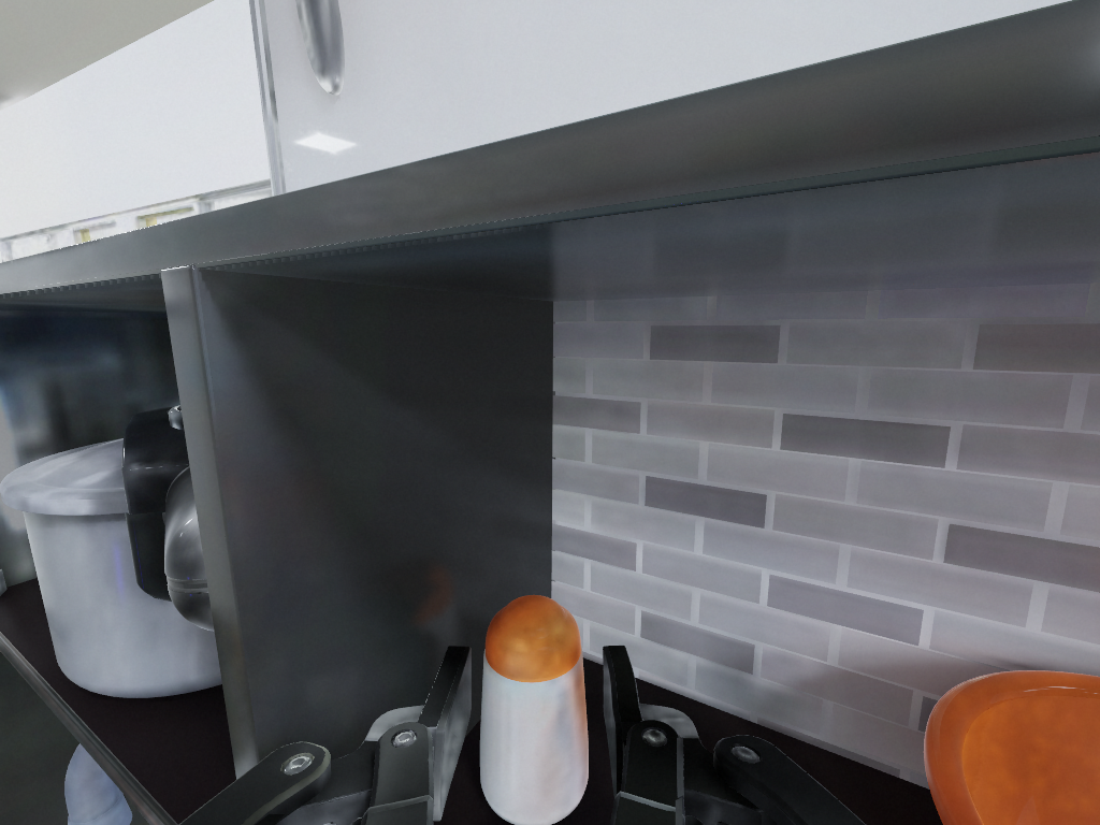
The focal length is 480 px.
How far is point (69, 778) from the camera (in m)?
0.223
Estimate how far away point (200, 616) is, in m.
0.117
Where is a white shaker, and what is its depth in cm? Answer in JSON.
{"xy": [539, 749], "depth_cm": 13.2}
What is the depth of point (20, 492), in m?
0.163
